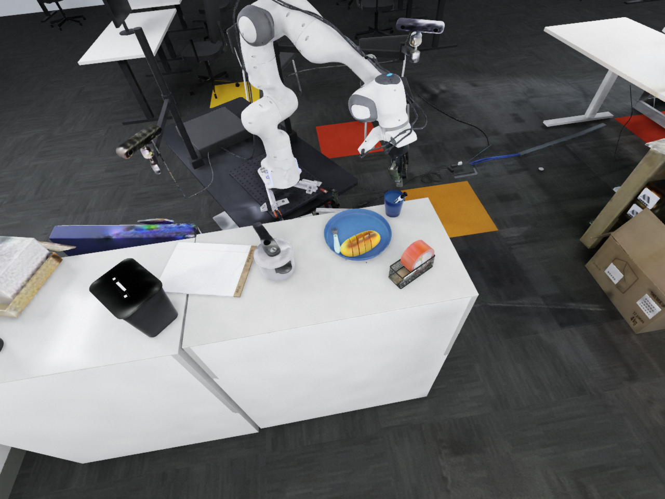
Taking depth into account, what's the distance between the black container at (153, 322) and the bin lid at (131, 289)? [feet]
0.4
Does the gap between the lens and the pot lid at (274, 253) exceed 2 ft? (Y/N)
Y
Where along the depth axis is the black container at (153, 322), counting from the camera? [feet]
3.2
Next: the bin lid at (131, 289) or the blue plate at (358, 221), which is closer to the camera?
bin lid
